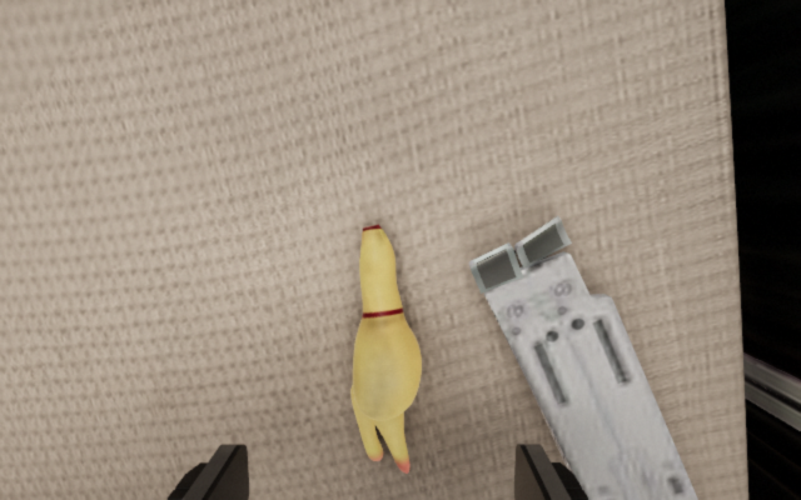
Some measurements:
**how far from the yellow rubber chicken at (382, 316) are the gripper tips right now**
9.7 cm

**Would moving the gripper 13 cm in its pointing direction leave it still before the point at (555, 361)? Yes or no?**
No

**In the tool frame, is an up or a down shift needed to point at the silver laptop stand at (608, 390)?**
Down

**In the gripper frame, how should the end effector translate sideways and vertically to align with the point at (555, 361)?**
9.6 cm to the right; 1.1 cm down

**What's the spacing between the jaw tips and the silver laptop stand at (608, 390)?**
16.5 cm

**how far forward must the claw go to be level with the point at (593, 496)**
10.2 cm

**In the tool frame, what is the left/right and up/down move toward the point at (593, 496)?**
12.4 cm to the right; 9.8 cm down

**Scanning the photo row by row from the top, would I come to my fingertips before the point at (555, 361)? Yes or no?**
No

